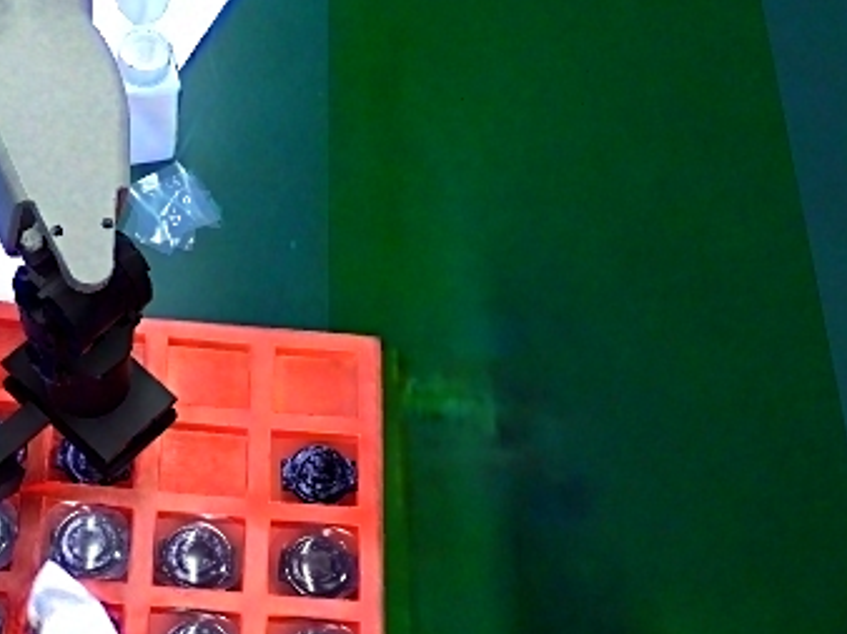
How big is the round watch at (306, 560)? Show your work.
Real size ≈ 6.6 cm
Endpoints: (268, 560), (360, 560)
Size in the image = 360 − 268 = 92 px
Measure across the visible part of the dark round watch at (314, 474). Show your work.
Real size ≈ 5.5 cm
Endpoints: (281, 474), (355, 474)
Size in the image = 355 − 281 = 74 px
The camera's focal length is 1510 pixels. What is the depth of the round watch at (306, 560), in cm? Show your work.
Depth = focal length × real size ÷ size in the image = 1510 × 6.6 ÷ 92 = 108.3 cm
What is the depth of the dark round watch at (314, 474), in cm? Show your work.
Depth = focal length × real size ÷ size in the image = 1510 × 5.5 ÷ 74 = 112.2 cm
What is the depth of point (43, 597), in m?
1.031
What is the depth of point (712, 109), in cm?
131.9
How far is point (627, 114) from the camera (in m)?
1.313
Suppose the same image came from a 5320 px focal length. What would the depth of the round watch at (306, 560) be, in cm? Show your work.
Depth = focal length × real size ÷ size in the image = 5320 × 6.6 ÷ 92 = 381.7 cm
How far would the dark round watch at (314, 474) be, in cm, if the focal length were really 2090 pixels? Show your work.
Depth = focal length × real size ÷ size in the image = 2090 × 5.5 ÷ 74 = 155.3 cm
